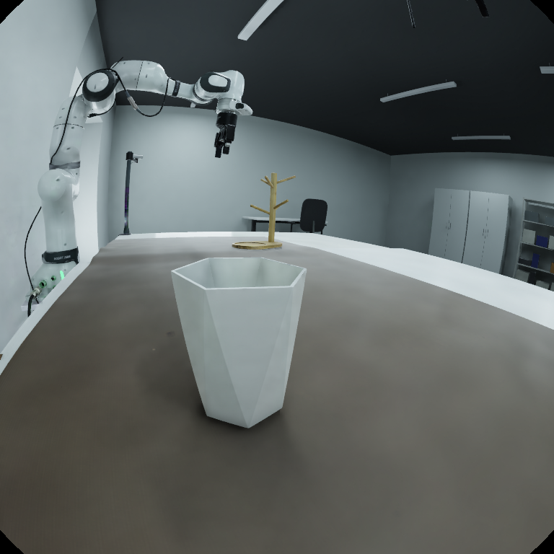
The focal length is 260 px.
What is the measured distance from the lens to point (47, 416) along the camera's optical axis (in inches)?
4.77

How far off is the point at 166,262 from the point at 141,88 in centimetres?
60.0

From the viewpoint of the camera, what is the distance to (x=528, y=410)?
0.14 metres

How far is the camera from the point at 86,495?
78mm

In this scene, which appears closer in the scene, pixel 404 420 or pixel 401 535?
pixel 401 535

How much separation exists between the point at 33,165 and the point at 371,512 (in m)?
1.86

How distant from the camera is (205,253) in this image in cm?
76.7

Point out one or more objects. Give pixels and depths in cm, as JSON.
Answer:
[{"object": "white cup", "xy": [252, 333], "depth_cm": 13.2}, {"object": "wooden rack", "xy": [272, 236], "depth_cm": 101.7}]

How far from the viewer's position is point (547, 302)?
456mm

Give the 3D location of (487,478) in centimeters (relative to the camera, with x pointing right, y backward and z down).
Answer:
(14.0, -9.2, 13.4)

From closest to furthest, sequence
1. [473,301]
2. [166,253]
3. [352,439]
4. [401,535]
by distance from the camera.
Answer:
[401,535], [352,439], [473,301], [166,253]

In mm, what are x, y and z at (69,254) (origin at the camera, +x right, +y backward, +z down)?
(-629, -606, -69)

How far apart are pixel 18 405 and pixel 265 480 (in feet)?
0.68

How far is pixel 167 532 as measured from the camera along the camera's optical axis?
0.07m

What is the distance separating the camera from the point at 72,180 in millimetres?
555

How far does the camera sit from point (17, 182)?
78.0cm

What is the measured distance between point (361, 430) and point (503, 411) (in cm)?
14.6

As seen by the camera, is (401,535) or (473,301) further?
(473,301)
